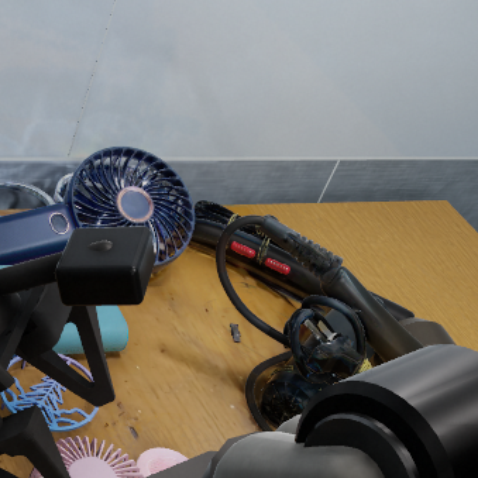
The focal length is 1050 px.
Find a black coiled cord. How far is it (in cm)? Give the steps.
Location: (336, 360)
Opposite edges: (292, 351), (360, 324)
Span in pixels = √((360 − 292)² + (351 − 324)²) = 73 px
Physical span ≈ 5.0 cm
Distance from the camera = focal length × physical span ÷ span in pixels = 1050 × 5.0 ÷ 73 = 71.9 cm
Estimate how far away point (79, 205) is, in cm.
82.7
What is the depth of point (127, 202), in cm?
81.5
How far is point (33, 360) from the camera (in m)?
0.635
